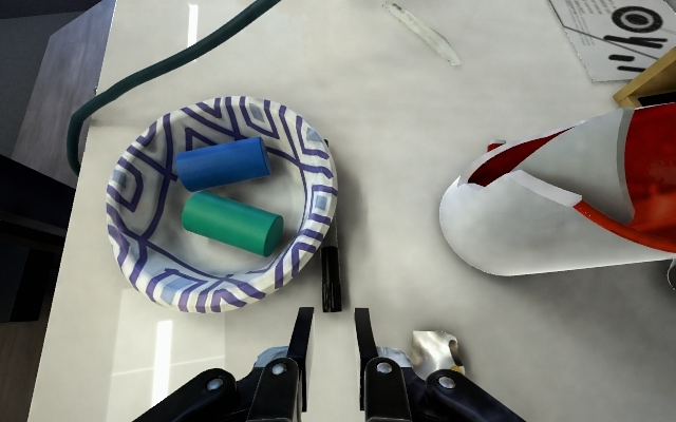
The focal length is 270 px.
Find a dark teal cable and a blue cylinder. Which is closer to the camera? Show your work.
Dark teal cable: pixel (139, 79), depth ≈ 20.4 cm
Blue cylinder: pixel (198, 161), depth ≈ 18.3 cm
Depths: 18.3 < 20.4
Closer to the camera: blue cylinder
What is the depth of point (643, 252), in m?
0.09
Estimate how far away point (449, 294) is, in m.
0.18
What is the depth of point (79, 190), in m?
0.21
